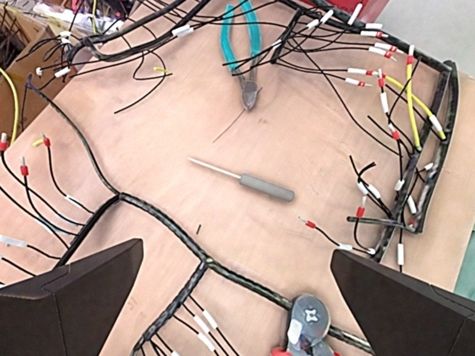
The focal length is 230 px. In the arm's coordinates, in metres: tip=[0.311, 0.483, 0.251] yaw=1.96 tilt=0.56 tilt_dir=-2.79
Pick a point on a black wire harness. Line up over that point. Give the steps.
Black wire harness: pixel (234, 278)
Where the gripper would land: (218, 258)
Offset right in the picture ≈ 0.019 m
Offset up in the picture ≈ -0.022 m
Picture right, in the arm's axes = (cos(yaw), sin(yaw)) = (cos(1.96), sin(1.96)) = (-0.379, 0.925)
Picture up, in the arm's axes = (-sin(yaw), cos(yaw)) = (-0.925, -0.379)
Move = offset right × picture right + offset up × picture up = 0.019 × (-0.379, 0.925) + (-0.022) × (-0.925, -0.379) = (0.013, 0.026) m
Target = tip + move = (0.311, 0.483) + (0.013, 0.026) = (0.324, 0.509) m
Length of the move = √(0.013² + 0.026²) = 0.029 m
Lined up to begin with (within 0.02 m)? 0.029 ≥ 0.02, so no
